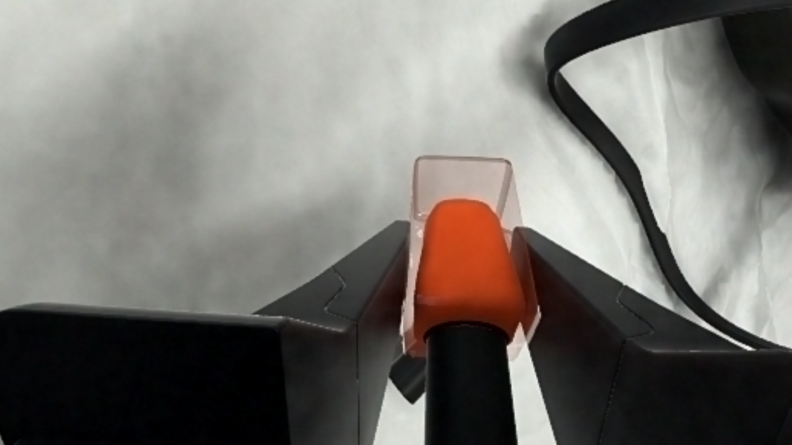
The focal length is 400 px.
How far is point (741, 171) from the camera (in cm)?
26.4
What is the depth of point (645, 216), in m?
0.220
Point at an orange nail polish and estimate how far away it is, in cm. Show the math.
Pixel: (468, 253)
Edges: (406, 255), (530, 262)
Size in the image = √((530 − 406)² + (262 − 255)²) = 124 px
Real size ≈ 2.6 cm
Distance = focal length × real size / size in the image = 400 × 2.6 / 124 = 8.4 cm
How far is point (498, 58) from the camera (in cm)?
18.2
